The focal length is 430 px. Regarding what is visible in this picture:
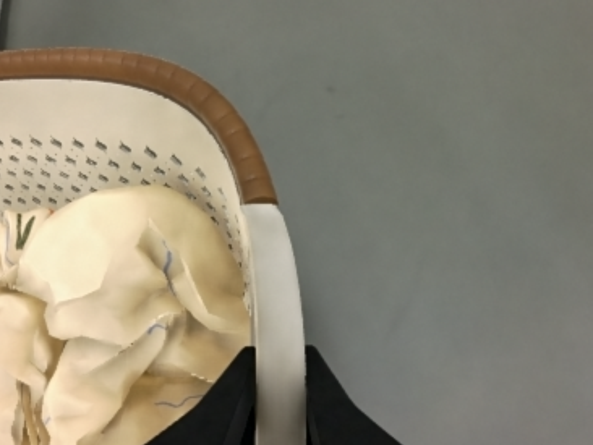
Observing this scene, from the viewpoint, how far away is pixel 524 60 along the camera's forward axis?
38.1 cm

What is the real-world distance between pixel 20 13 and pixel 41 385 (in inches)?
18.88

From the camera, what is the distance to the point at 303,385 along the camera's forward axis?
84 mm

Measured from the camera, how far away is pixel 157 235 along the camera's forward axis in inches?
6.74

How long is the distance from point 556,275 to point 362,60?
0.259 meters

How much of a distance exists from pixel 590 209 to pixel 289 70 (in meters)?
0.307

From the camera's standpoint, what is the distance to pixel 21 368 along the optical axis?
0.142 m

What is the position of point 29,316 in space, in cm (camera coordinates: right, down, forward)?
(-10.3, 4.0, 14.5)

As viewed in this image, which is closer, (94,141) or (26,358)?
(26,358)

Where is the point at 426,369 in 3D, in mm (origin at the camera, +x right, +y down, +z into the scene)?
(94, 108, 292)

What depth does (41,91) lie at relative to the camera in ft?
0.469

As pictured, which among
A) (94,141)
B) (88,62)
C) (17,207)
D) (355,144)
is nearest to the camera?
(88,62)

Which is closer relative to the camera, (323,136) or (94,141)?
(94,141)

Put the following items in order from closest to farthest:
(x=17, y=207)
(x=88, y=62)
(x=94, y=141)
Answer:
(x=88, y=62) → (x=94, y=141) → (x=17, y=207)

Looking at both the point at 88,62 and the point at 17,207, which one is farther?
the point at 17,207

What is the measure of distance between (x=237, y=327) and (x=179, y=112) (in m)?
0.094

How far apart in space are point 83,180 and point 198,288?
0.098 m

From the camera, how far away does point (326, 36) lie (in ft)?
1.270

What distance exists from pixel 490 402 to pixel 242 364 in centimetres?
26.8

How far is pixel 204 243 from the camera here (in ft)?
0.632

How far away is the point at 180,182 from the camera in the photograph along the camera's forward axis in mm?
195

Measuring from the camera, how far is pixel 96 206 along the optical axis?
0.155 m

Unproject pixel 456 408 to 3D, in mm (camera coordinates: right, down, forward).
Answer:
(116, 138, 282)
